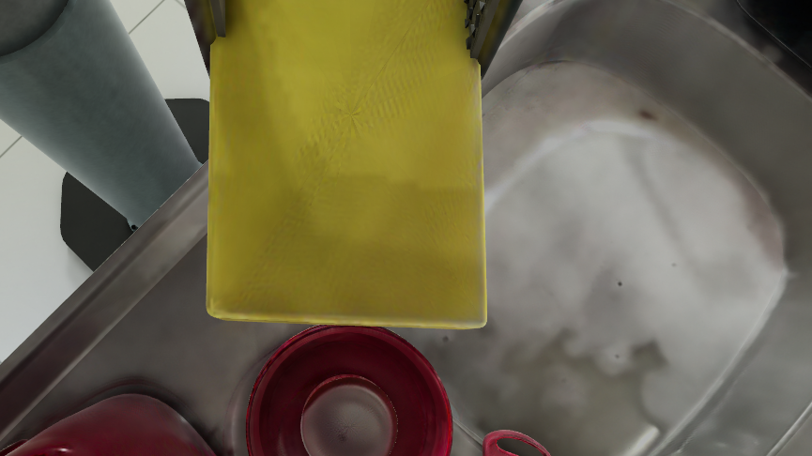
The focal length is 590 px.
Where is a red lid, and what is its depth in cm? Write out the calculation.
Pixel: (377, 405)
Edge pixels: (245, 429), (453, 432)
Span in the image = √((453 - 245)² + (432 - 429)²) = 208 px
Actual span ≈ 12.9 cm
Depth = focal length × actual span / span in the image = 590 × 12.9 / 208 = 36.6 cm
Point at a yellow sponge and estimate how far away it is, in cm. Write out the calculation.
Pixel: (327, 12)
Edge pixels: (209, 117), (481, 122)
Span in the image = √((481 - 209)² + (122 - 117)²) = 272 px
Actual span ≈ 7.2 cm
Depth = focal length × actual span / span in the image = 590 × 7.2 / 272 = 15.6 cm
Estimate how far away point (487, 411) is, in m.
0.492
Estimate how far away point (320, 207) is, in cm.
15.0
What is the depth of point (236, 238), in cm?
14.6
